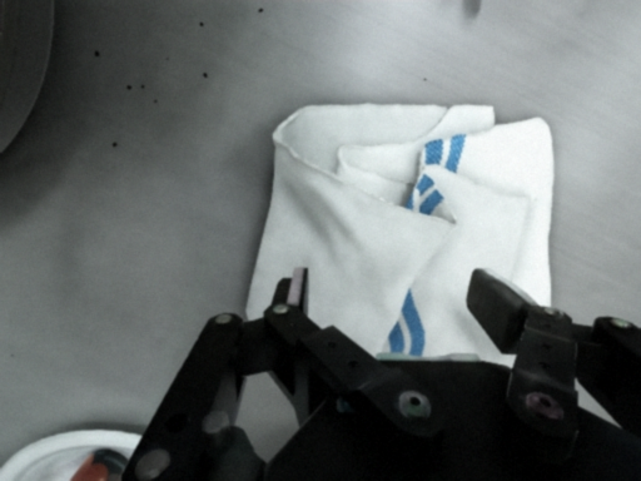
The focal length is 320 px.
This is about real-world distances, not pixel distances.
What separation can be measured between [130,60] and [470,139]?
0.688 feet

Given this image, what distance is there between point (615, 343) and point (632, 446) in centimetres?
4.2

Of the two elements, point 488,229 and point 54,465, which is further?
point 54,465

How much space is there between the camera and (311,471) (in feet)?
0.20

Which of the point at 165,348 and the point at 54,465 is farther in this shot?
the point at 54,465

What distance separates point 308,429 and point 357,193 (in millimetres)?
117

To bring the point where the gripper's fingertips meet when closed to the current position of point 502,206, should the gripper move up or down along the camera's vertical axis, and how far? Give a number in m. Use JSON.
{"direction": "up", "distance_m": 0.040}

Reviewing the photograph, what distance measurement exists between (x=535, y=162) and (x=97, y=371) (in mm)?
352

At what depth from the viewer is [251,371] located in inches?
4.21

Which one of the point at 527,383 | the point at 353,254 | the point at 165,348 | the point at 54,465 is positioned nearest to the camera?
the point at 527,383

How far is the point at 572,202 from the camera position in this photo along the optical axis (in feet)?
0.70

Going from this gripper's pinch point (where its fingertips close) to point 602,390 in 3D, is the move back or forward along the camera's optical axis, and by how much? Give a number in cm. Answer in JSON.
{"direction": "back", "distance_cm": 6.3}

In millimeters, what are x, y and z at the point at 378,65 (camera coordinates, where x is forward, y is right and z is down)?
(192, 35, -105)

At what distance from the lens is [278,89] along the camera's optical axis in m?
0.20

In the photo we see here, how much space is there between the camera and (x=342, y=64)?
192 millimetres

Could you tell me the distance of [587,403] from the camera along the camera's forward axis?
260 mm

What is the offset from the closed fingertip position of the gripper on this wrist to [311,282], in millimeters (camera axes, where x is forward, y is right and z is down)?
(40, -39, 8)

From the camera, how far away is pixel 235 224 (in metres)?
0.22

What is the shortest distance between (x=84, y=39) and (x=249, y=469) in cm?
24.3

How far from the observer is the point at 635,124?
200 mm

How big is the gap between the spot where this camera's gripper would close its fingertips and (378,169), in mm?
74

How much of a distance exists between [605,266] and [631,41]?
0.463 feet

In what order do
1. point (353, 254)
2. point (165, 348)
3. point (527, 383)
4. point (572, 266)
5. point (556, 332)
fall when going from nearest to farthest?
point (527, 383), point (556, 332), point (353, 254), point (572, 266), point (165, 348)

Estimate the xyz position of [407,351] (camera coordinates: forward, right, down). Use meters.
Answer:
(0.223, 0.061, 0.077)

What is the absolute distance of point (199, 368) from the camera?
8.4cm

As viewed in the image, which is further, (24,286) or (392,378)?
(24,286)

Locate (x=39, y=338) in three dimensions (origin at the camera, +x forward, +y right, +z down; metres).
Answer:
(0.249, -0.218, 0.076)
